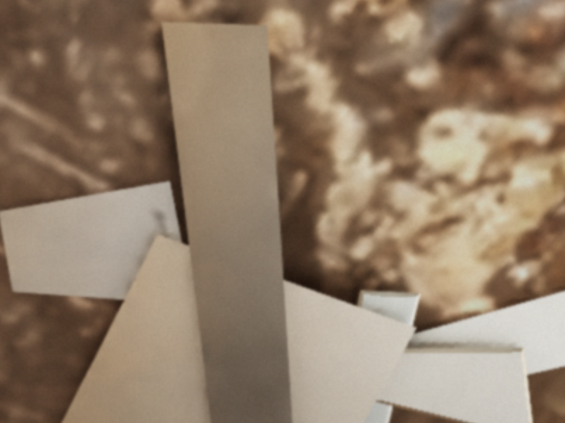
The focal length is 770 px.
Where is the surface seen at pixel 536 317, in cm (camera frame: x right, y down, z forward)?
(7.2, 3.0, 22.1)

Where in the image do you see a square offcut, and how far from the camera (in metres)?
[119,392], 0.217 metres

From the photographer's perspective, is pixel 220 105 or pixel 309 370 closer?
pixel 220 105

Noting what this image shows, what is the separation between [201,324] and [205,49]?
0.07 m

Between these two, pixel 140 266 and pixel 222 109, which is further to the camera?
pixel 140 266

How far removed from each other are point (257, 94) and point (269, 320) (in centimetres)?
6.1

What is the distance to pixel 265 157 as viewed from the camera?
188 millimetres

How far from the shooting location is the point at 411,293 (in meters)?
0.21

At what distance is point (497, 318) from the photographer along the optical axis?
22.0cm

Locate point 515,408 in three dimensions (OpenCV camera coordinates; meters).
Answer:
(0.069, 0.059, 0.230)

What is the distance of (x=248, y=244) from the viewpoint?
0.20m

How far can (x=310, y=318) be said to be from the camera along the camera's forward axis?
0.21 meters

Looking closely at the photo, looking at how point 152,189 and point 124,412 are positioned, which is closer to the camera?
point 152,189

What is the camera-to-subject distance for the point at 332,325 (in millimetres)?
210

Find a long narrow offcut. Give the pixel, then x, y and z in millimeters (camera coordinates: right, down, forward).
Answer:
[243, 247], at (-10, 9, 197)

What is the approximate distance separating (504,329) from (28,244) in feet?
0.44

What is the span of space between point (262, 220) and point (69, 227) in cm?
5.1

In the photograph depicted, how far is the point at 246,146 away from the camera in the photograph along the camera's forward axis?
0.19 m

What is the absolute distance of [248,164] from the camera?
0.620 feet
